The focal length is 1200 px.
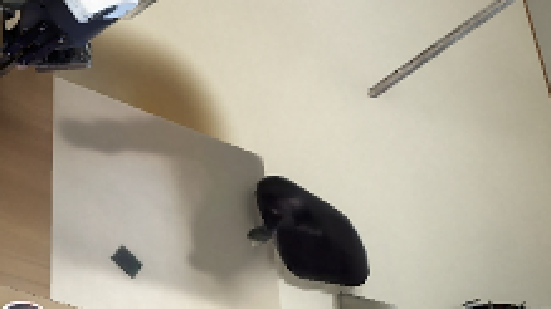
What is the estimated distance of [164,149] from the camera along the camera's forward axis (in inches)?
99.62

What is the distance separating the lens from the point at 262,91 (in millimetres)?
2867

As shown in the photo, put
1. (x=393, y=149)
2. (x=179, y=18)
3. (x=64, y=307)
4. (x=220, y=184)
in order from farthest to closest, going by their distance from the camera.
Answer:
(x=393, y=149) > (x=179, y=18) > (x=220, y=184) > (x=64, y=307)

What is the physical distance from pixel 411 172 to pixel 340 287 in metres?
0.55

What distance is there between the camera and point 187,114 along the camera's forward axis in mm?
2636

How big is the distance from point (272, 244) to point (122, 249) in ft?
1.40

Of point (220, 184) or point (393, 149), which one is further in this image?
point (393, 149)

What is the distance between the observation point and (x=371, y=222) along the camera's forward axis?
2910 mm

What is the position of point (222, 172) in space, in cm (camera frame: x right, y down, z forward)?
(-11.6, 3.9, 262.3)

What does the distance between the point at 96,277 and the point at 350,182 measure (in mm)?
890

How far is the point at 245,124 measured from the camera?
9.054 ft

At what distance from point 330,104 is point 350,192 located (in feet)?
0.84

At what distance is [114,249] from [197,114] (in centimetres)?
47.7

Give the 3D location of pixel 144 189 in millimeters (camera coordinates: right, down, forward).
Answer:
(-266, 72, 2430)

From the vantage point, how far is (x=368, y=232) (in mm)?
2883

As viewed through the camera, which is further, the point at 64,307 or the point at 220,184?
the point at 220,184

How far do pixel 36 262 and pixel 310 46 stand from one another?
6.376ft

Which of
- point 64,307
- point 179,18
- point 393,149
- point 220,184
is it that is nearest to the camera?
point 64,307

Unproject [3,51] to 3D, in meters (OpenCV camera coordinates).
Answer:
(-0.283, -0.107, 1.244)

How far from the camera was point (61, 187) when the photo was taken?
228.0 cm

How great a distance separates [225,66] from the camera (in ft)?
9.23

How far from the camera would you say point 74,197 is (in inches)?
90.13
